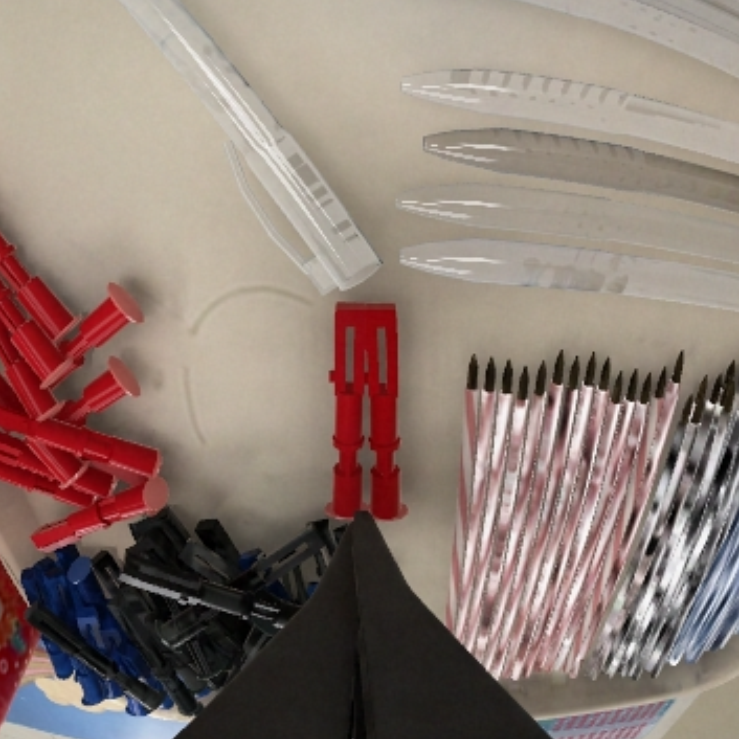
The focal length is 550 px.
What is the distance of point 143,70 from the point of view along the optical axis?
89mm

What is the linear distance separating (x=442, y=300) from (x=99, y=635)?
136 millimetres

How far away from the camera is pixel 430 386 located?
12.1cm

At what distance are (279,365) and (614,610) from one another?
13.1 centimetres

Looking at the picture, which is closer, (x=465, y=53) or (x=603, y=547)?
(x=465, y=53)

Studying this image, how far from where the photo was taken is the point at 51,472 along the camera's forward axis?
0.12m

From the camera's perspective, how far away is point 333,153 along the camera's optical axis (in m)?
0.10

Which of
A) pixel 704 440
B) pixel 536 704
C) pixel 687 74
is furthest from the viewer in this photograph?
pixel 536 704

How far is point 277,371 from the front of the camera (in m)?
0.12

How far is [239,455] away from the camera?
0.423 feet

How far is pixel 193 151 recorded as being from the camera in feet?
0.32

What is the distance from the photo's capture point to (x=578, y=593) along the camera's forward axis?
0.15m

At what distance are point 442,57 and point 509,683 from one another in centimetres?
19.4

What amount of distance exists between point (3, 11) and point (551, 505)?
0.562 ft

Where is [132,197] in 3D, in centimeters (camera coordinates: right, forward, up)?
(-4.7, 10.1, 3.6)

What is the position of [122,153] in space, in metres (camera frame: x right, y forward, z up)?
(-0.048, 0.097, 0.044)

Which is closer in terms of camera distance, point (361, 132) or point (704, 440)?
point (361, 132)
